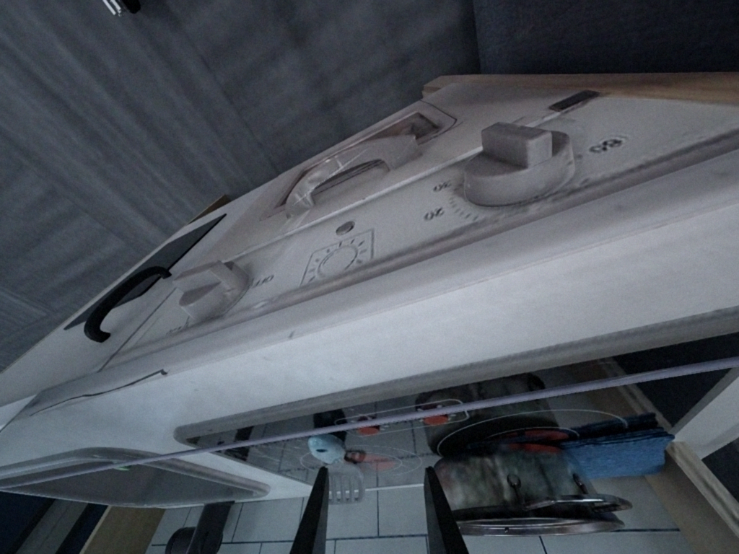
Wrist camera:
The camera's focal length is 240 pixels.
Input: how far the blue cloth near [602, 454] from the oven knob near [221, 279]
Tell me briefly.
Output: That's roughly 0.255 m.
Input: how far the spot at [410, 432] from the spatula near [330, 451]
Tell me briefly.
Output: That's roughly 0.047 m.
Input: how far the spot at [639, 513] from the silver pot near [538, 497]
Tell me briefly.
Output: That's roughly 0.175 m.
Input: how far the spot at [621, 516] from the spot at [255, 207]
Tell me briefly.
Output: That's roughly 0.475 m.
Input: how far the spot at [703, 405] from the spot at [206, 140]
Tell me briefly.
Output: That's roughly 0.865 m.
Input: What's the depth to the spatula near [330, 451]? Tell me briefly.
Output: Around 0.121 m.
